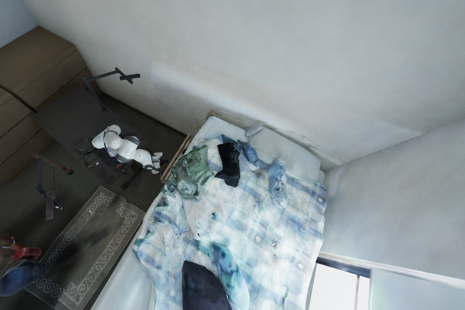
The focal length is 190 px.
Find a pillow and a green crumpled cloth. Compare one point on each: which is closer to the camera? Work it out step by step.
Pillow: pixel (266, 139), depth: about 175.3 cm
Green crumpled cloth: pixel (192, 178), depth: about 150.1 cm
Comparison: 150.1 < 175.3
Closer to the camera: green crumpled cloth
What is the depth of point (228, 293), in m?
1.180
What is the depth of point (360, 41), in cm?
98.7
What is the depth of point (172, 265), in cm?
130.4
